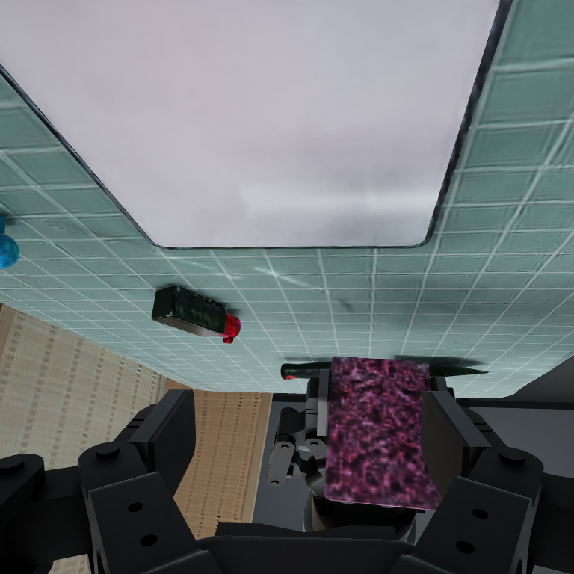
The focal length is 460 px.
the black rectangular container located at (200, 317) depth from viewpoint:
49.9 centimetres
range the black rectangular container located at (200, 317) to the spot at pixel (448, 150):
32.3 centimetres
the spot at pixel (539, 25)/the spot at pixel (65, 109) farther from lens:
The spot at pixel (65, 109)
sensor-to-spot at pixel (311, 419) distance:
26.8 centimetres
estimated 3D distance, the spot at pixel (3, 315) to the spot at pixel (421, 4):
62.4 centimetres
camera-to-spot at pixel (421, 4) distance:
17.8 centimetres
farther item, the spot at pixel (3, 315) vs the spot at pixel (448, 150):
The spot at pixel (3, 315)
